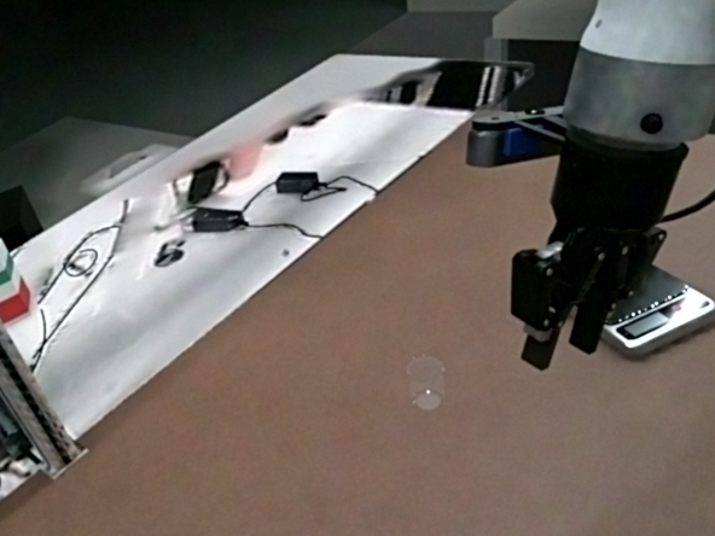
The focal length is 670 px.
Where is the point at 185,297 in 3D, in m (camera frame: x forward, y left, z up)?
(1.203, 0.315, -0.054)

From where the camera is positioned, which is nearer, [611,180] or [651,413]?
[611,180]

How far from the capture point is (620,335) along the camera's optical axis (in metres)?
0.94

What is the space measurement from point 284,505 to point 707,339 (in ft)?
1.93

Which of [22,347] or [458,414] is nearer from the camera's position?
[458,414]

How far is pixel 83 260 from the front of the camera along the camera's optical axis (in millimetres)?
1370

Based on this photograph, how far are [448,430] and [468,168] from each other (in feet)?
2.29

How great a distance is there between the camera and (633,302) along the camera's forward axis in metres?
0.99

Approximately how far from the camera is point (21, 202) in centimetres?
194.4

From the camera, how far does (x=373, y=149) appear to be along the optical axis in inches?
62.40

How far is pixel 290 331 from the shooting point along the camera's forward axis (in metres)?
1.07

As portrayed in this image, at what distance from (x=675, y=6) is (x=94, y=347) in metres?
0.98

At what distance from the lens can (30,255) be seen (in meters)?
1.42

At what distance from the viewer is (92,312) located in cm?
120.6

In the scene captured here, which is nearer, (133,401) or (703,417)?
(703,417)

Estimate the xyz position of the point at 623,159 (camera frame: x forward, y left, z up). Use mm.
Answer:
(467, -165, 66)

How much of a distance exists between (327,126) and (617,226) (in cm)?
131.3
